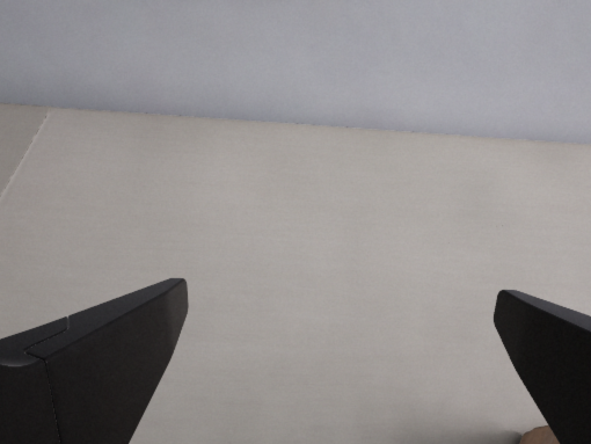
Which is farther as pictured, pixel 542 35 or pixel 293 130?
pixel 293 130

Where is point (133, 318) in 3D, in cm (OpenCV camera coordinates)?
(-3.4, 2.0, 7.9)

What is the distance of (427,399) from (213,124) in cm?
43.5

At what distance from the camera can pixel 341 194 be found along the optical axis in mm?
492

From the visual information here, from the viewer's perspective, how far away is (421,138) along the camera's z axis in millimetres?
557

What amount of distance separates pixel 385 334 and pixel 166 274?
24.4 centimetres

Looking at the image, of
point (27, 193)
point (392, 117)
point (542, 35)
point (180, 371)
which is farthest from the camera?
point (392, 117)

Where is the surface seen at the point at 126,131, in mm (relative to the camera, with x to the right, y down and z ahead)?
(-235, -126, 530)

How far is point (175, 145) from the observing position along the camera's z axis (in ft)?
1.709

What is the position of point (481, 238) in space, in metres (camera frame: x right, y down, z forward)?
(0.229, 0.020, 0.468)

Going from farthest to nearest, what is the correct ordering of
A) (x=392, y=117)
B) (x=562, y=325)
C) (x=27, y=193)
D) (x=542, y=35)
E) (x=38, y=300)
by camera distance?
(x=392, y=117)
(x=27, y=193)
(x=542, y=35)
(x=38, y=300)
(x=562, y=325)

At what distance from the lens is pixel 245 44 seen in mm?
456

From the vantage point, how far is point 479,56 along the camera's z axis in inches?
18.03

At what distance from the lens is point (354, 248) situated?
0.449 m

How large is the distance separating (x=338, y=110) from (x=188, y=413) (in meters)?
0.412

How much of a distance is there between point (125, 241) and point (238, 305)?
0.502 ft

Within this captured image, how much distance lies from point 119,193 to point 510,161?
1.744 feet

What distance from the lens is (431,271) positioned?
438 millimetres

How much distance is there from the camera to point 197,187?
48.4 cm

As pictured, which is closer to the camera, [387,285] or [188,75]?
[387,285]

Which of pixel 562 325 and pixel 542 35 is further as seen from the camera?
pixel 542 35

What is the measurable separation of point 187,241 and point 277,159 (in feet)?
0.548

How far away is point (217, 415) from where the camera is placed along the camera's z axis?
34.5 cm
